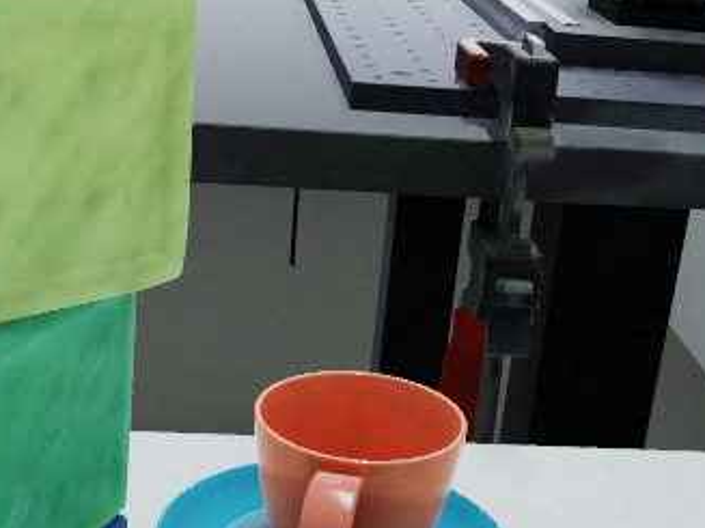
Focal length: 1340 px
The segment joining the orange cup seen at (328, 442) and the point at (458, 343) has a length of two hundred fifty-six millimetres.
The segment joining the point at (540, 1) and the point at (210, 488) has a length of four hundred forty-five millimetres.
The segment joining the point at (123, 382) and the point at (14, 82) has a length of seventy millimetres.
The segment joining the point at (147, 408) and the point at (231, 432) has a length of one hundred forty-four millimetres.
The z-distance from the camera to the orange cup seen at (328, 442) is three hundred ninety-two millimetres.
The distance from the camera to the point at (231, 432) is one thousand nine hundred eighty millimetres.
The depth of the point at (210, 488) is three hundred ninety-two millimetres.
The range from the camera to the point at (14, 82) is one hundred ninety-nine millimetres.
